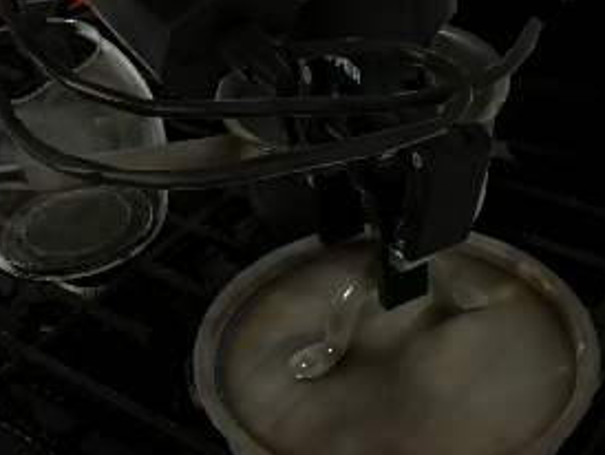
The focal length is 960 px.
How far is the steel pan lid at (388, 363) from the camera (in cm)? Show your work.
Actual span: about 19.3 cm
Opposite edges: (194, 347), (598, 381)
Span in the image = sqrt((598 - 194)^2 + (381 - 347)^2) = 405 px
Distance from the camera = focal length * actual span / span in the image = 960 * 19.3 / 405 = 45.7 cm
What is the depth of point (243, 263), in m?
0.753
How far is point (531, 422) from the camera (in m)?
0.430
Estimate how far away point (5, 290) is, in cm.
75.5
